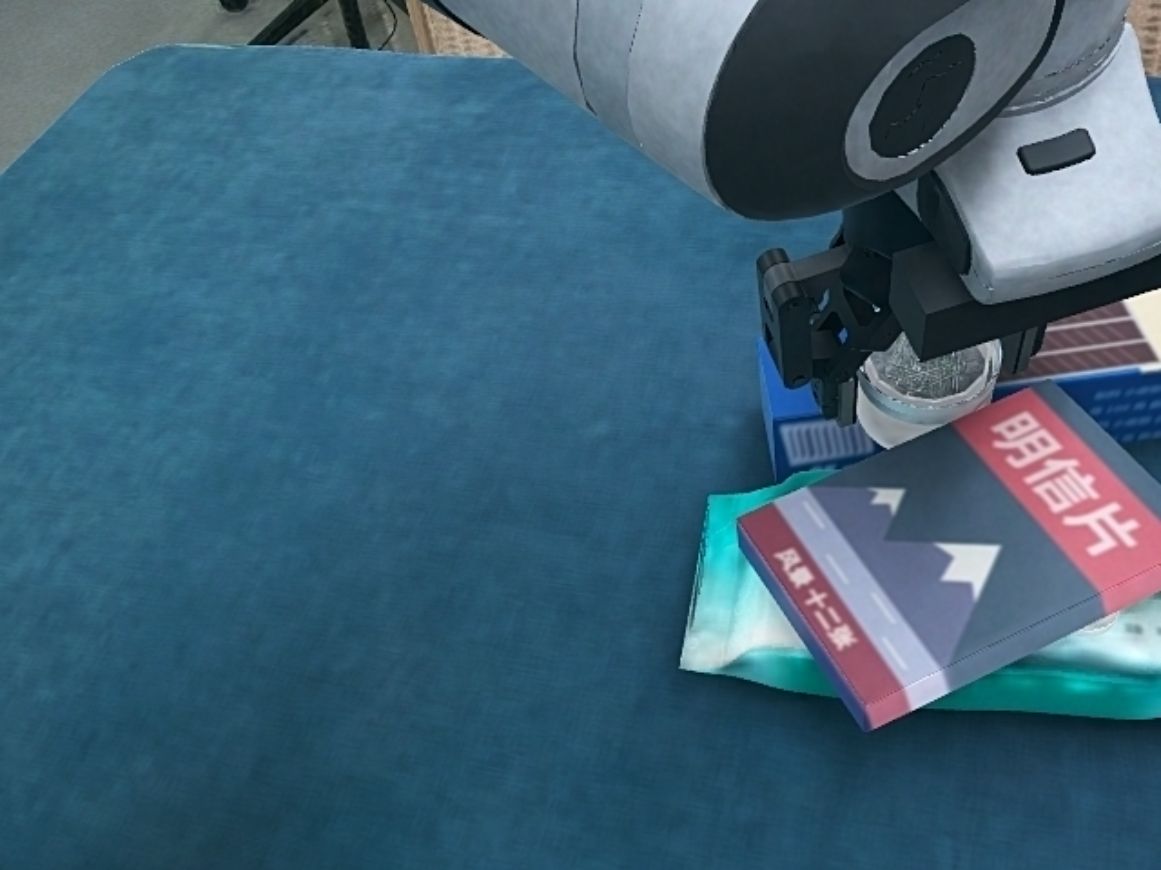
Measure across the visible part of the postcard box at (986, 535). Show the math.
Physical size ~ 15.0 cm
Endpoints: (794, 628), (1137, 463)
Size in pixels = sqrt((1137 - 794)**2 + (628 - 463)**2) = 381 px
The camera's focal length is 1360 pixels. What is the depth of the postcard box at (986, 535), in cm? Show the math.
Depth = focal length * physical size / size in pixels = 1360 * 15.0 / 381 = 53.5 cm
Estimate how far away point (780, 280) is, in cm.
49.3
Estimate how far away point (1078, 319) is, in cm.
61.3
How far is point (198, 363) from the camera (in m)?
0.753
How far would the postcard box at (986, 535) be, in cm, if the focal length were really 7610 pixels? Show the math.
Depth = focal length * physical size / size in pixels = 7610 * 15.0 / 381 = 299.6 cm
